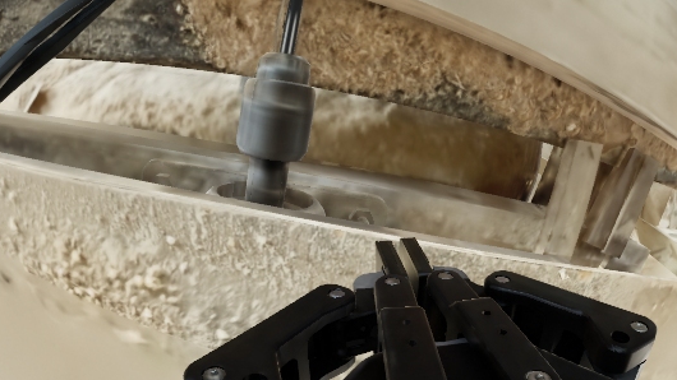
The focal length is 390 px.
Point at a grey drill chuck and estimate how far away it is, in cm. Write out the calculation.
Location: (279, 83)
Edges: (242, 94), (313, 105)
Span in pixels = sqrt((313 - 242)^2 + (105 - 94)^2) = 72 px
Actual span ≈ 5.0 cm
Distance from the camera = focal length * actual span / span in pixels = 390 * 5.0 / 72 = 27.1 cm
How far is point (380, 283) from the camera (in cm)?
12.1
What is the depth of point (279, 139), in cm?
26.0
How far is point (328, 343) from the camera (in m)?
0.116
